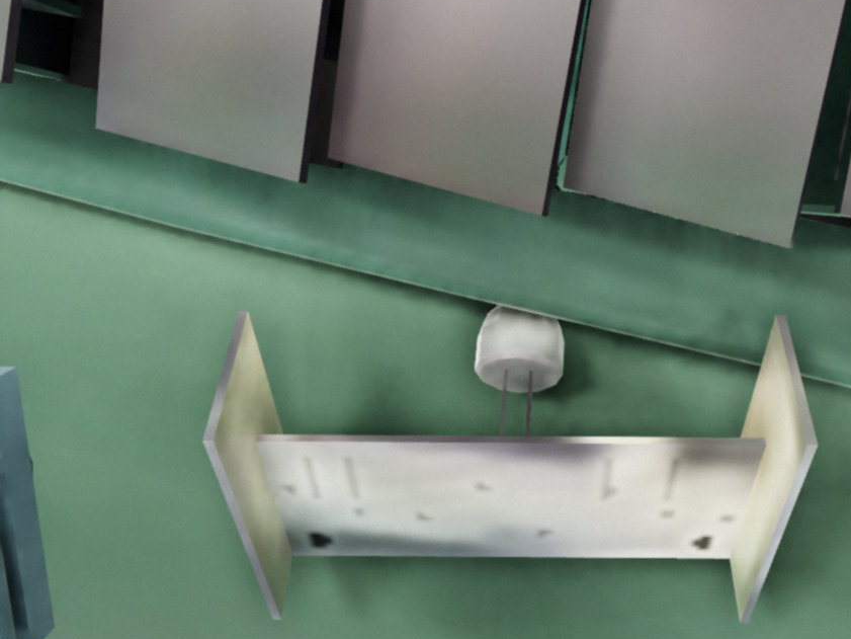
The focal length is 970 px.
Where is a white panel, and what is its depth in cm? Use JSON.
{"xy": [444, 511], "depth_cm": 13.9}
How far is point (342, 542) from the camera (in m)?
0.145
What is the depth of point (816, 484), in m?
0.154
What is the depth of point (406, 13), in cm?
8.4
